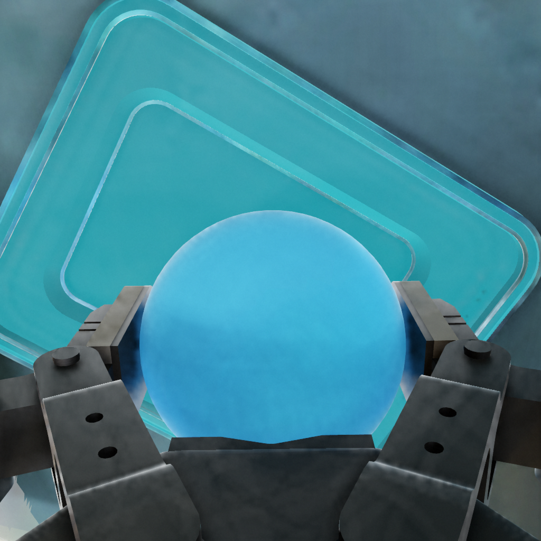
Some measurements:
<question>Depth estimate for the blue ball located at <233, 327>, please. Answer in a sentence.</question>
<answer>I'd estimate 114 millimeters.</answer>
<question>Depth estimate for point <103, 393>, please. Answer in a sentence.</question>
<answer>I'd estimate 91 millimeters.</answer>
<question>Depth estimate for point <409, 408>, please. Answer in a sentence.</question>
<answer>I'd estimate 86 millimeters.</answer>
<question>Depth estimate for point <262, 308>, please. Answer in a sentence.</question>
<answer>I'd estimate 114 millimeters.</answer>
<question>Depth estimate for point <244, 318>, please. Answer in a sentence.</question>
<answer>I'd estimate 114 millimeters.</answer>
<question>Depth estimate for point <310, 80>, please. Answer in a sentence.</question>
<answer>I'd estimate 169 millimeters.</answer>
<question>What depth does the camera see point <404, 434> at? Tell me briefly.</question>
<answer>Roughly 80 millimeters.</answer>
